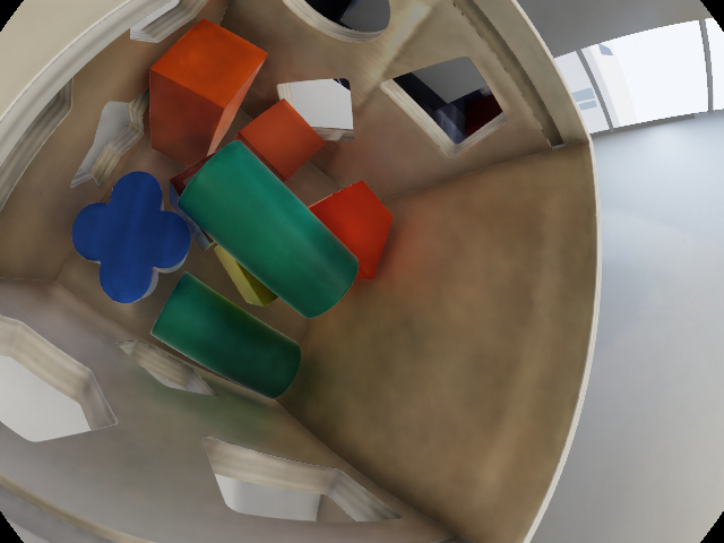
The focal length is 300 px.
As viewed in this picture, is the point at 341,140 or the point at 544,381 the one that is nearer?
the point at 544,381

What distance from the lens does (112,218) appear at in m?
0.069

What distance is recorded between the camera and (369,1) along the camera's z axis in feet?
2.803

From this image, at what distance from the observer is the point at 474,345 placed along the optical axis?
75 mm

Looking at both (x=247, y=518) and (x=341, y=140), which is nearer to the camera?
(x=247, y=518)

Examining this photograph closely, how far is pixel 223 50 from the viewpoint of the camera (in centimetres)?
7.0

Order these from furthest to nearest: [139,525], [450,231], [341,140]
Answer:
[341,140] > [450,231] > [139,525]

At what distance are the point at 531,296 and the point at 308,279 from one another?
6.5 centimetres

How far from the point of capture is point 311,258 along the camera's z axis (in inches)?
3.58

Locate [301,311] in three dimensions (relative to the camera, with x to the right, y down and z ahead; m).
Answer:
(-0.021, 0.014, 0.101)

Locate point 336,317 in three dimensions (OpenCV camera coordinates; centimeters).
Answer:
(-1.2, 2.1, 13.5)

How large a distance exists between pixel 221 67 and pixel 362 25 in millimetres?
1353

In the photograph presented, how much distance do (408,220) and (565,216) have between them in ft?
0.237

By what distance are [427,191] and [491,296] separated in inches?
2.78

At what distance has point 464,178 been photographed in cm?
11.7

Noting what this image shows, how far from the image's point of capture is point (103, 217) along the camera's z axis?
68 mm

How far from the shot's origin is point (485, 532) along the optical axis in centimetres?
4.3
